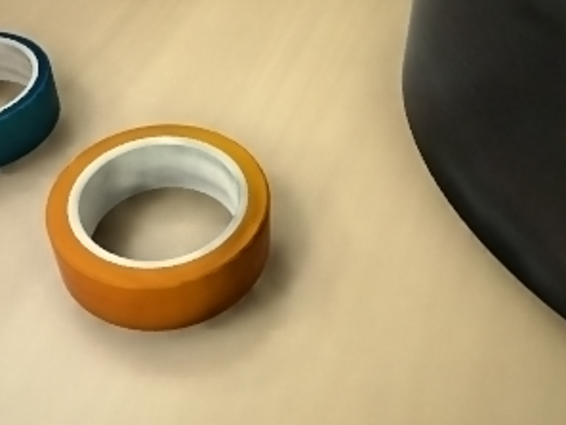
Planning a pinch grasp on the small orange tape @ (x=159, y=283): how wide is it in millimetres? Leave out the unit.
34
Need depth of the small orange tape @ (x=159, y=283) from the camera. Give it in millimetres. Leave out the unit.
102
